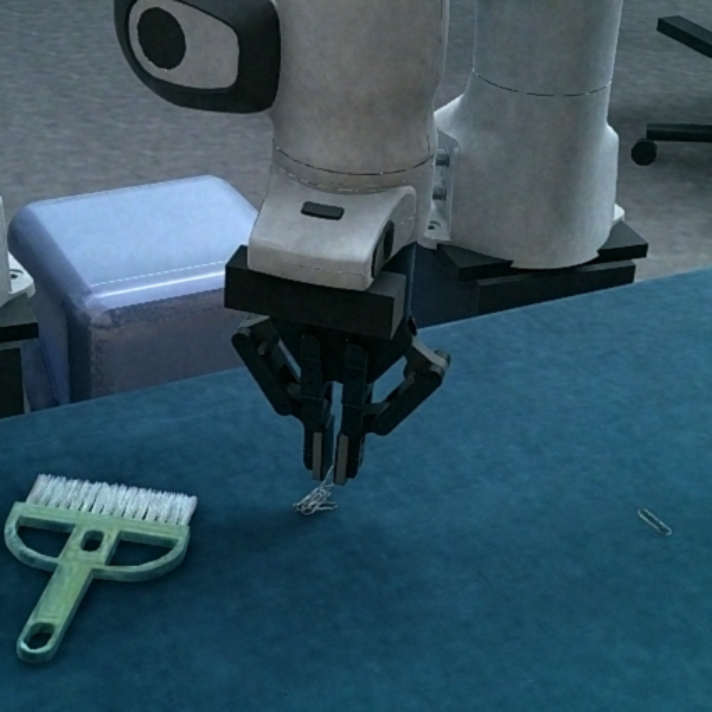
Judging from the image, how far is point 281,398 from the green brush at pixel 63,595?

16.9 cm.

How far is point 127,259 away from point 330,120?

46.9 cm.

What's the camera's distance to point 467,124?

122.3 cm.

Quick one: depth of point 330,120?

77.7 cm.

